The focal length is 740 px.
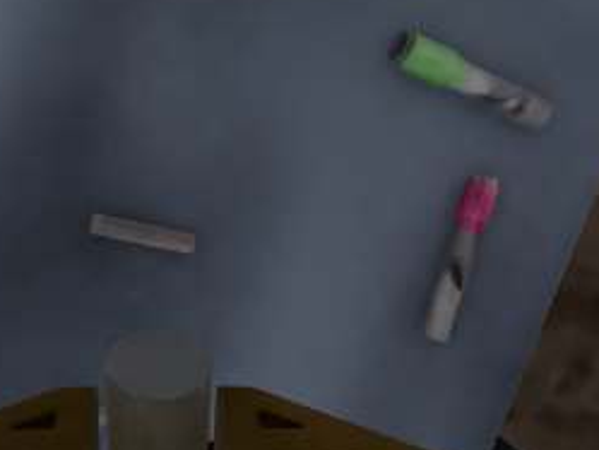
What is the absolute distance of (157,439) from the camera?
0.078 m

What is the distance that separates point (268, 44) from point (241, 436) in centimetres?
32.9

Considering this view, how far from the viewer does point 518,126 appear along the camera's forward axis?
449mm

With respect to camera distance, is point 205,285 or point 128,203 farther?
point 205,285

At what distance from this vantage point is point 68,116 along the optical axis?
35.6 cm

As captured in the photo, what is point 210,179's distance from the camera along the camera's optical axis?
391 millimetres

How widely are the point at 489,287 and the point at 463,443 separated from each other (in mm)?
102

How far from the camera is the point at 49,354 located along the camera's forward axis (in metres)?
0.382

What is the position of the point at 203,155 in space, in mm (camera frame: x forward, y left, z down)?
(386, 51, -37)

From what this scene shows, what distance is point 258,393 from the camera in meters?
0.089

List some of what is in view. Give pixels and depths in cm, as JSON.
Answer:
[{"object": "pink capped marker", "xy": [441, 309], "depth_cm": 44.6}, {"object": "green capped marker", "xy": [535, 109], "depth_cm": 43.1}]

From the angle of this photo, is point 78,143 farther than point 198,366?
Yes

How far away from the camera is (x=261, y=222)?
0.407m

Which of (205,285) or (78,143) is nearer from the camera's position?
(78,143)

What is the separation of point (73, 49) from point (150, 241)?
0.344ft

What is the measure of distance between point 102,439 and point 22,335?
0.077 meters

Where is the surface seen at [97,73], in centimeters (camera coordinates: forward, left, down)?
(35.6, 10.0, -7.6)

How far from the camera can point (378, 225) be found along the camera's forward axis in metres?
0.433
